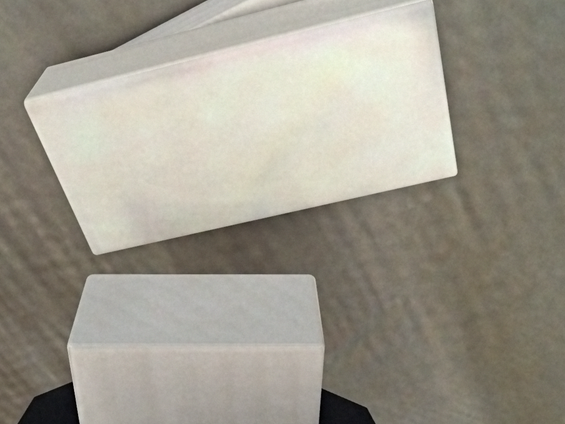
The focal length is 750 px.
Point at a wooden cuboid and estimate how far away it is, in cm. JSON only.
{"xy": [236, 130], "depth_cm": 11.1}
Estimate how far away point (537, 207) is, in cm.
15.4
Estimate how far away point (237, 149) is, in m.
0.112
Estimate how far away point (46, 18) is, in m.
0.134
